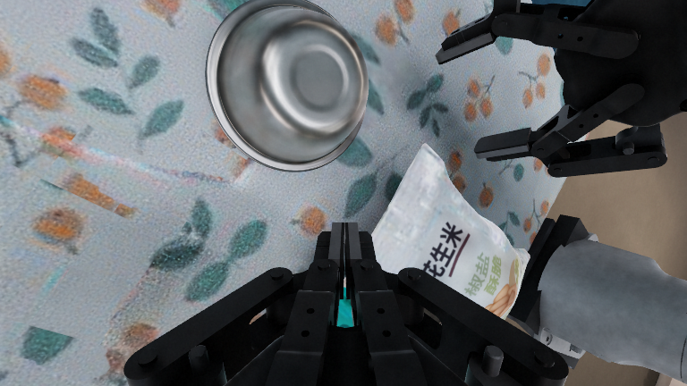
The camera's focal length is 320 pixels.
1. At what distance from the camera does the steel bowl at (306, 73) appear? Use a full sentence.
In camera coordinates, the steel bowl at (306, 73) has a depth of 8.2in.
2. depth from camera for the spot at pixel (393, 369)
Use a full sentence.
Seen from the camera, the spot at pixel (393, 369) lies at a depth of 3.1in.
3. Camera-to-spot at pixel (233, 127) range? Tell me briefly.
The depth of the spot at pixel (233, 127) is 9.1in.
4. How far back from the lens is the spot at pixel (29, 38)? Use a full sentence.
The photo places the spot at pixel (29, 38) at a depth of 6.9in.
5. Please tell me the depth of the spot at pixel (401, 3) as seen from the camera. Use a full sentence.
The spot at pixel (401, 3) appears at a camera distance of 11.3in.
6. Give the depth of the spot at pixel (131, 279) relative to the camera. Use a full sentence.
The z-distance from the camera to the spot at pixel (131, 279) is 8.4in.
